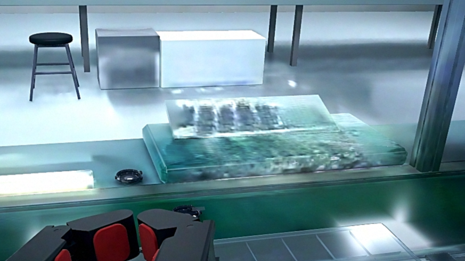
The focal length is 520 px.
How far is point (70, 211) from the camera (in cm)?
83.2
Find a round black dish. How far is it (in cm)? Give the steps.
Position in the image: (132, 177)
Endpoints: (115, 176), (141, 176)
Span in the image = 141 - 115 = 26 px
Actual span ~ 4.7 cm
Distance from the camera = focal length * actual span / span in the image = 520 * 4.7 / 26 = 94.0 cm
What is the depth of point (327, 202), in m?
0.88
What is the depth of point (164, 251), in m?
0.36
